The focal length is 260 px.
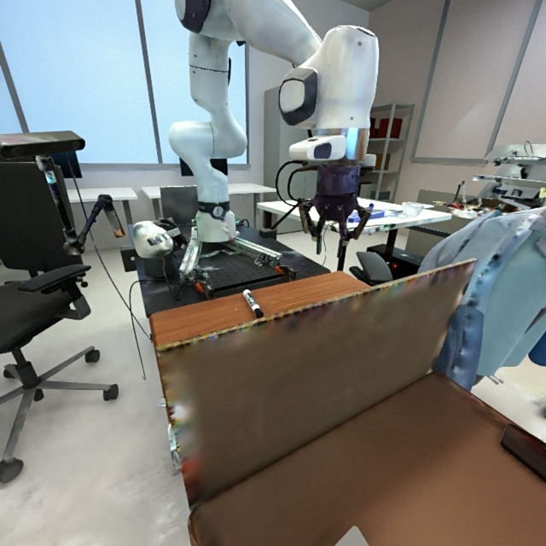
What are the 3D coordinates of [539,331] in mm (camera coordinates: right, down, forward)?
(772, 169, 759)

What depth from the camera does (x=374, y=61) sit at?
379mm

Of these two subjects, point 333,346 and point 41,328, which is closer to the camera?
point 333,346

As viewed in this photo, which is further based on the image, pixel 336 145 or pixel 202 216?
pixel 202 216

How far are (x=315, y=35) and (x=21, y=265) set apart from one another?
5.010 ft

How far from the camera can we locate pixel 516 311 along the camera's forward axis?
0.68 meters

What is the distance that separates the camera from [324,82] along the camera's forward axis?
39.9cm

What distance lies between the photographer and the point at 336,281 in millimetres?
803

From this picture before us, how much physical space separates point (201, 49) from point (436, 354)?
3.197 ft

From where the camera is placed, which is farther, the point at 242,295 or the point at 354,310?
the point at 242,295

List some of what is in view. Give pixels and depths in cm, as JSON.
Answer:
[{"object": "dark rectangular slab", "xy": [516, 437], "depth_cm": 48.1}, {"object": "cardboard backdrop", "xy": [345, 353], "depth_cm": 42.8}, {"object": "chair", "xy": [30, 315], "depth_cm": 100.2}]

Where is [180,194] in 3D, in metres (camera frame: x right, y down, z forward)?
(-0.464, -0.396, 1.315)

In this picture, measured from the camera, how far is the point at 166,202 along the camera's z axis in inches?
51.52

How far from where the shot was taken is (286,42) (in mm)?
533

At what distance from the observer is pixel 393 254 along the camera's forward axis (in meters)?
2.00

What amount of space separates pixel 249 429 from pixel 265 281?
492 mm

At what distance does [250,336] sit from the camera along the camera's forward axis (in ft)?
1.03

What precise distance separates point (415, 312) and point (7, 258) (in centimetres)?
168.8
